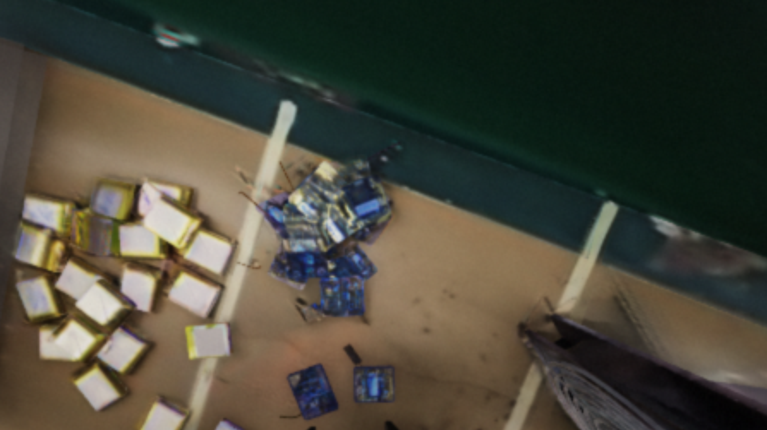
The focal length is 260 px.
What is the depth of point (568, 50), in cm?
19.2
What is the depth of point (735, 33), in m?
0.191
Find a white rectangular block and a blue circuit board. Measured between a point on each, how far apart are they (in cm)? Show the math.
White rectangular block: at (172, 422), depth ≈ 20.7 cm
Blue circuit board: at (381, 379), depth ≈ 20.6 cm
Difference in the image plane ≈ 16.7 cm
Depth difference = 20.7 - 20.6 = 0.1 cm
Straight-line distance = sqrt(difference in the image plane^2 + depth difference^2) = sqrt(16.7^2 + 0.1^2) = 16.7 cm
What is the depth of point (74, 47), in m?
0.191
